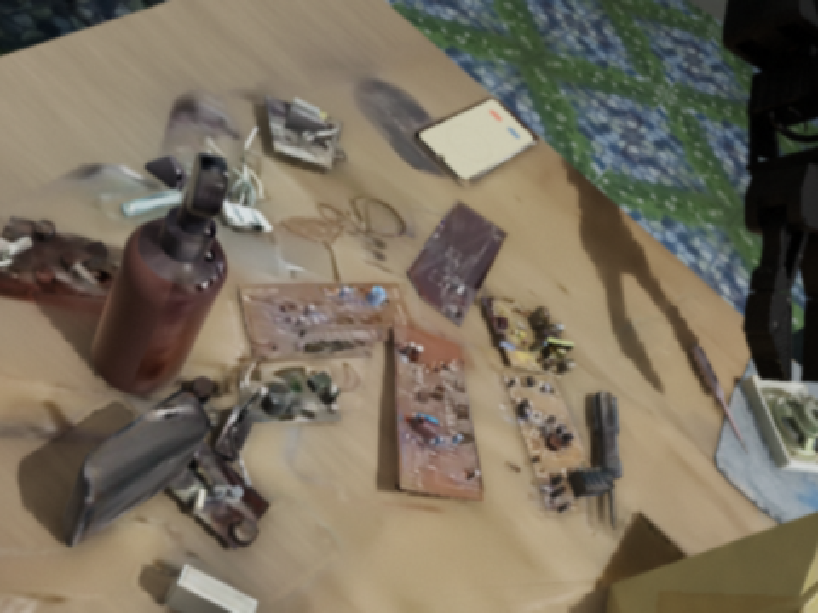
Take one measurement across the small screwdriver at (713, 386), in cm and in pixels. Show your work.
Physical size ≈ 12.2 cm
Edges: (692, 342), (747, 453)
Apparent size = sqrt((747 - 692)^2 + (453 - 342)^2) = 124 px
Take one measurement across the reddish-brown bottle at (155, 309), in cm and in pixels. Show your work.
Physical size ≈ 5.9 cm
Edges: (110, 291), (202, 328)
Apparent size = sqrt((202 - 110)^2 + (328 - 291)^2) = 99 px
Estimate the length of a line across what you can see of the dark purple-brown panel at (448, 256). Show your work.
Physical size ≈ 6.4 cm
Edges: (427, 241), (483, 280)
Apparent size = sqrt((483 - 427)^2 + (280 - 241)^2) = 68 px
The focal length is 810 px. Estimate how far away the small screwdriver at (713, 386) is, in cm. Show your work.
Depth = focal length * physical size / apparent size = 810 * 12.2 / 124 = 79.7 cm
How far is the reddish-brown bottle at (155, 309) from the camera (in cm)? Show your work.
Depth = focal length * physical size / apparent size = 810 * 5.9 / 99 = 48.3 cm
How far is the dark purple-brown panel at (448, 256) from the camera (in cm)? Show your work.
Depth = focal length * physical size / apparent size = 810 * 6.4 / 68 = 76.2 cm
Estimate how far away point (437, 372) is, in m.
0.661
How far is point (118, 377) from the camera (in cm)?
52.9
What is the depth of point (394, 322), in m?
0.675
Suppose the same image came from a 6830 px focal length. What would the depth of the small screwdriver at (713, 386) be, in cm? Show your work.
Depth = focal length * physical size / apparent size = 6830 * 12.2 / 124 = 672.0 cm
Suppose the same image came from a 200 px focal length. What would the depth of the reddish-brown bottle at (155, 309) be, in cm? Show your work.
Depth = focal length * physical size / apparent size = 200 * 5.9 / 99 = 11.9 cm
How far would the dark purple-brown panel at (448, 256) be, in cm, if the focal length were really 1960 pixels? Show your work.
Depth = focal length * physical size / apparent size = 1960 * 6.4 / 68 = 184.5 cm
